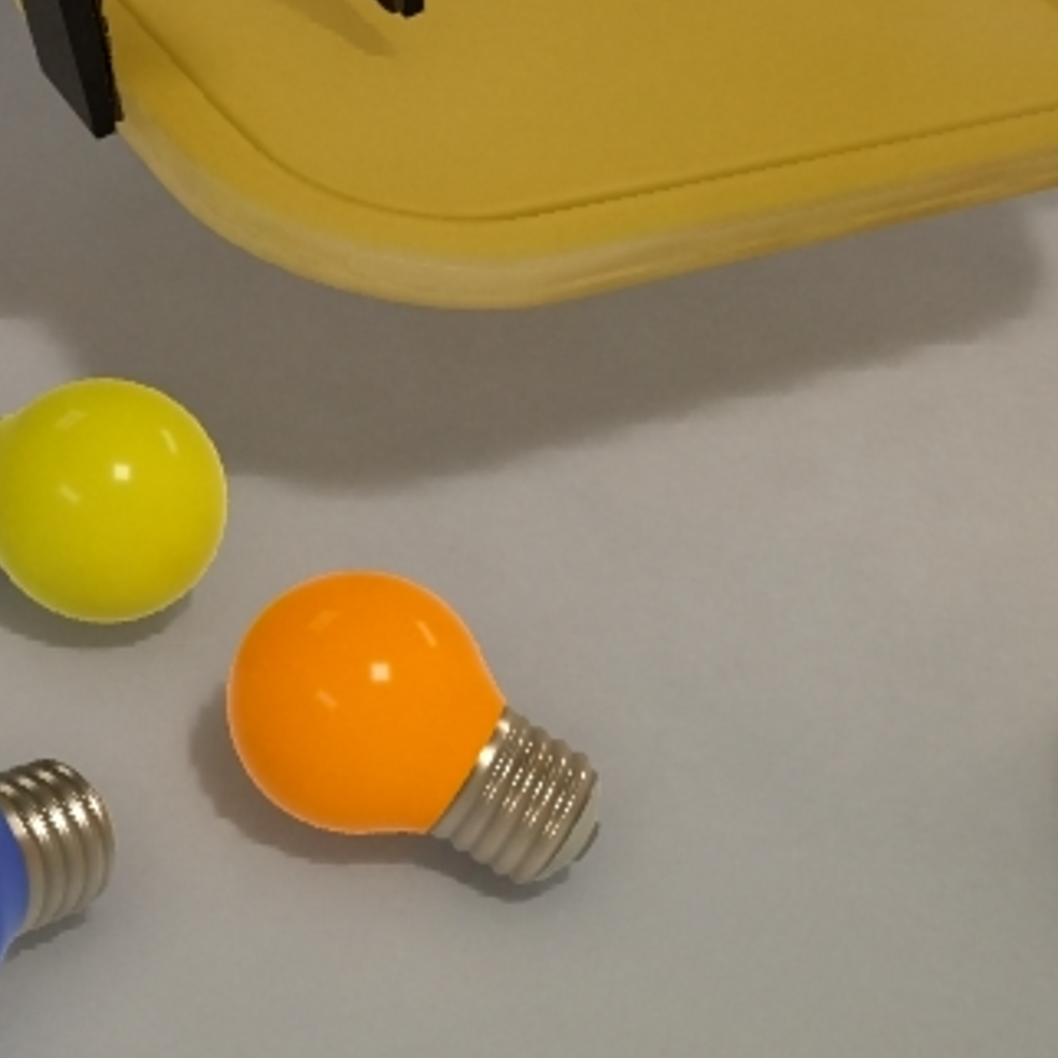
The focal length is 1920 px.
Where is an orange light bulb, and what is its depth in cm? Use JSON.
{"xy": [376, 731], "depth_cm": 29.8}
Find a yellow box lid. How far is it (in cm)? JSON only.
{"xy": [619, 67], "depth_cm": 38.8}
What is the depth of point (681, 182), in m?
0.359
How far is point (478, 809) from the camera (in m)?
0.309
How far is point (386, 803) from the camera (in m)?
0.305
